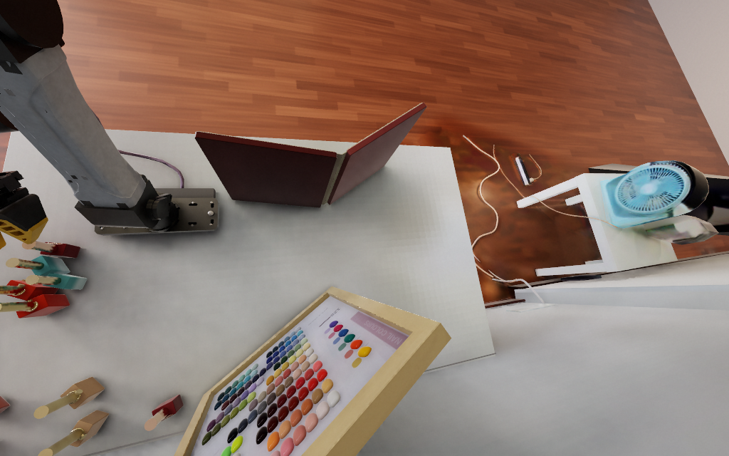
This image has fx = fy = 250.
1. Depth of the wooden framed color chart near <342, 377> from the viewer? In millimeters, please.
247
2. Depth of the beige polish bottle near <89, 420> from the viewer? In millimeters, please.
386
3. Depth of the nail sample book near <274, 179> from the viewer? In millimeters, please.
460
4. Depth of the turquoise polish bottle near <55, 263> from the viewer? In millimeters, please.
428
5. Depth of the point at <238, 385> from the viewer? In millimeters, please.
400
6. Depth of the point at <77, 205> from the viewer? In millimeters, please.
339
